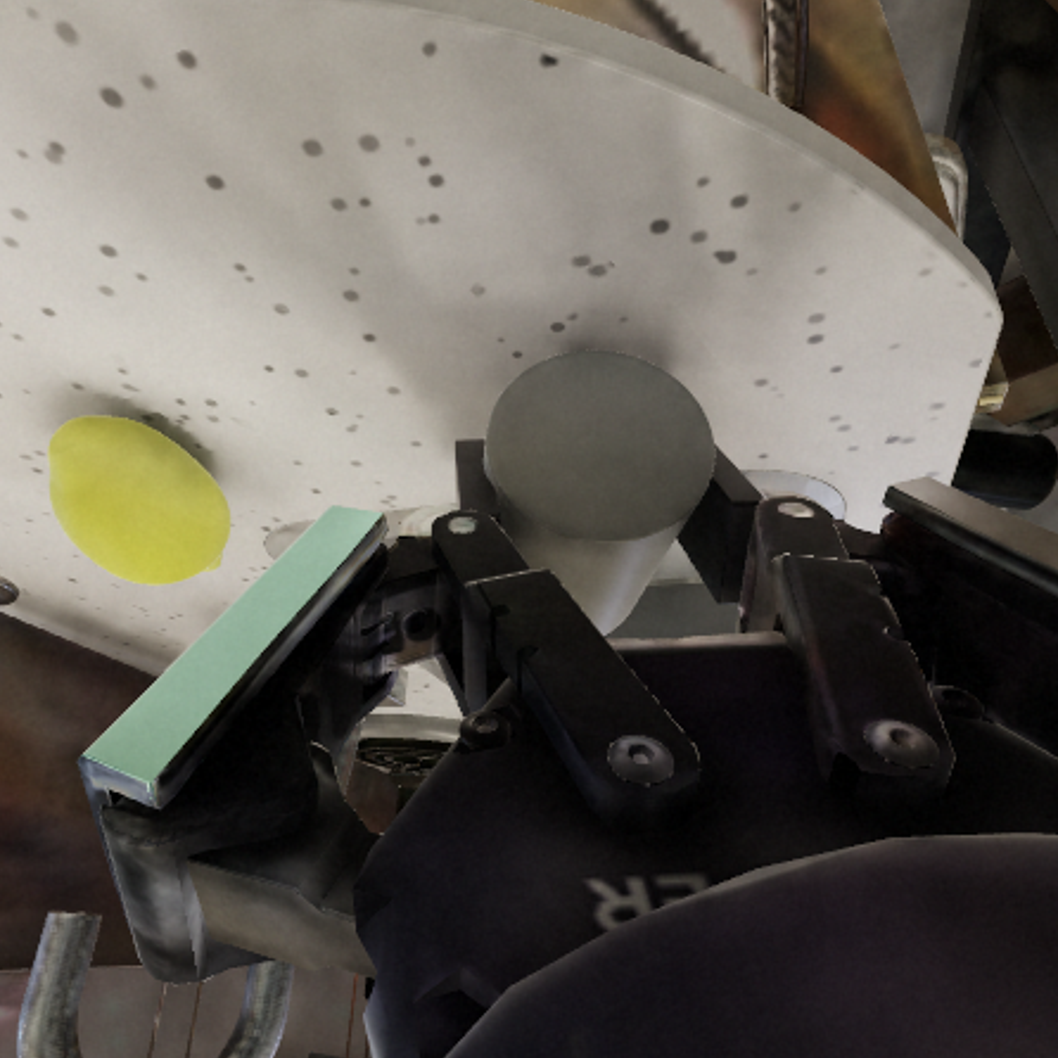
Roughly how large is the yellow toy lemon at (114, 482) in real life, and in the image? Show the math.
Real size ≈ 5.4 cm
Opposite edges: (59, 427), (203, 571)
Size in the image = √((203 − 59)² + (571 − 427)²) = 204 px
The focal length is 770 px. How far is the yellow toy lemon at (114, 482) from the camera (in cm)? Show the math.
Depth = focal length × real size ÷ size in the image = 770 × 5.4 ÷ 204 = 20.4 cm
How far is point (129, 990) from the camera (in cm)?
38.3
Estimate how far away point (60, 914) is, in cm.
27.4
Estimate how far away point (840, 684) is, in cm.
8.2
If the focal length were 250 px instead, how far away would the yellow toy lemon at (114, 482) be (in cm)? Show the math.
Depth = focal length × real size ÷ size in the image = 250 × 5.4 ÷ 204 = 6.6 cm
